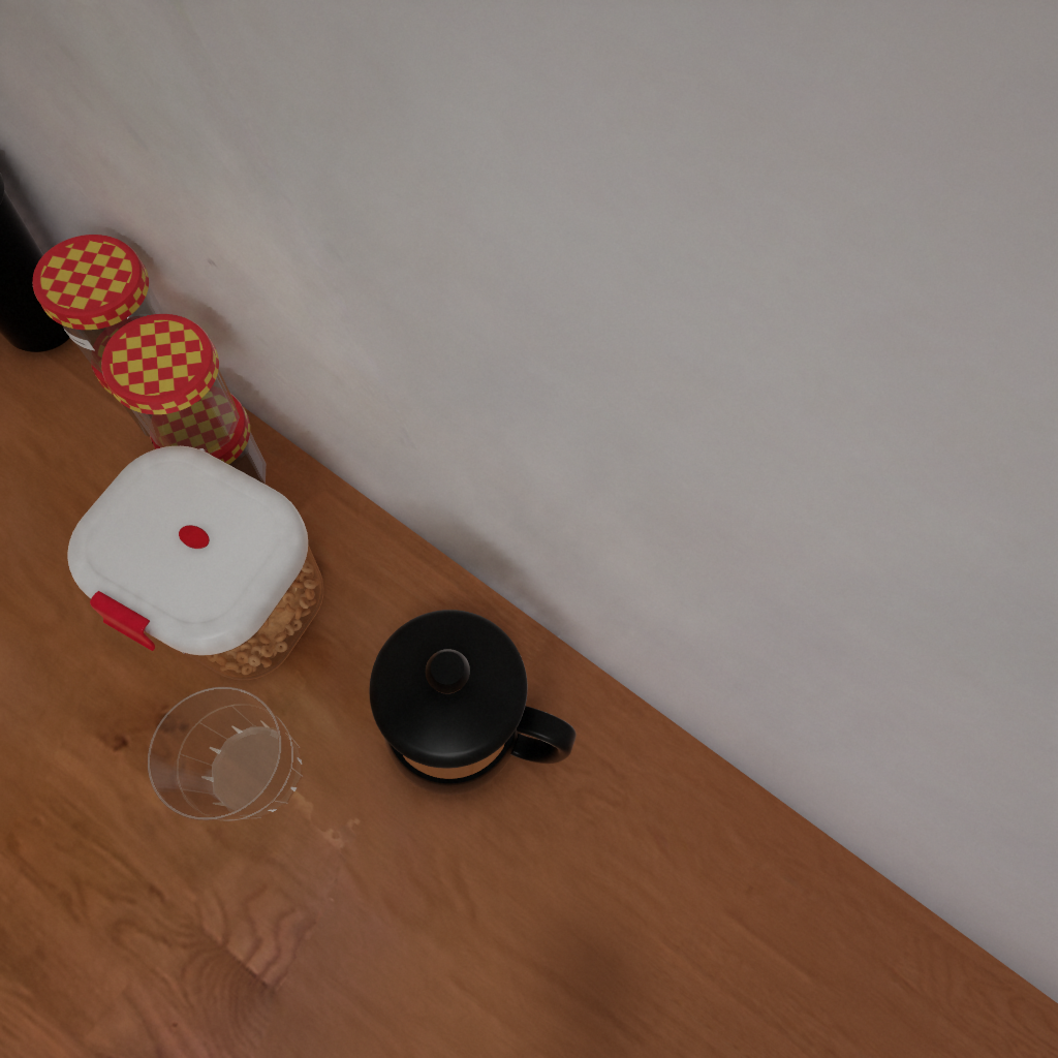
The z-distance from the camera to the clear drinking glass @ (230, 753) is 65.4 centimetres.
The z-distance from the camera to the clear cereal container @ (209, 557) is 57.9 centimetres.
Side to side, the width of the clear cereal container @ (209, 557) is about 18.9 centimetres.
